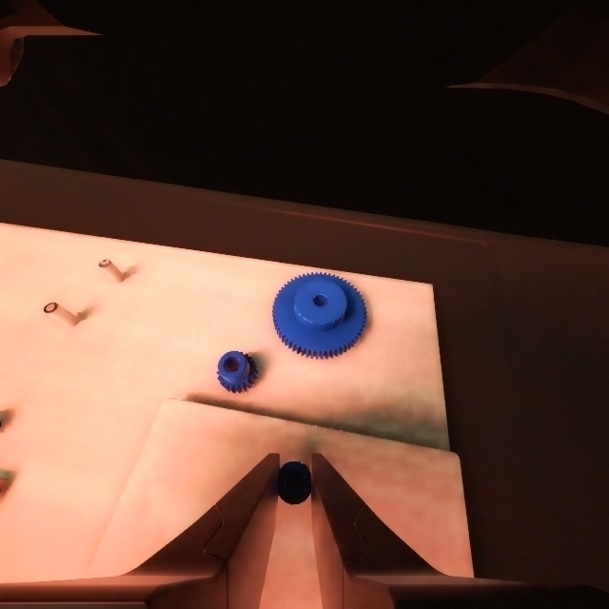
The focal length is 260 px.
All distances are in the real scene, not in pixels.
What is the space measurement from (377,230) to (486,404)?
15.5 centimetres

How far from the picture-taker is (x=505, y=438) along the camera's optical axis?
146 mm

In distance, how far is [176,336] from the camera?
169 millimetres

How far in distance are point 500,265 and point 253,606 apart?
0.828ft

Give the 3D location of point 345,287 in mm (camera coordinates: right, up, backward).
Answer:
(29, 12, -178)

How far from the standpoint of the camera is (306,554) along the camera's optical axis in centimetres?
10.4

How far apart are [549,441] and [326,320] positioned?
142mm

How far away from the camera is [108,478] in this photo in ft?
0.421

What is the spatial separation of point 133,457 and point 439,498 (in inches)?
5.87

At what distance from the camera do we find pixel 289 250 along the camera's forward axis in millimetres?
218

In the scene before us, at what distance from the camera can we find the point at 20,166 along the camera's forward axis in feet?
0.908

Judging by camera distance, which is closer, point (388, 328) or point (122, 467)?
point (122, 467)

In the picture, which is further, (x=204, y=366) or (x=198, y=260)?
(x=198, y=260)

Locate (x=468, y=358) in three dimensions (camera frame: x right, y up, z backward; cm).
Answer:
(10.8, -3.5, -17.0)

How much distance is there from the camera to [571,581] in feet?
0.380

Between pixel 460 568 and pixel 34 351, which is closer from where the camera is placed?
pixel 460 568

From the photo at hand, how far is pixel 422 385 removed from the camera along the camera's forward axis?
0.505 feet
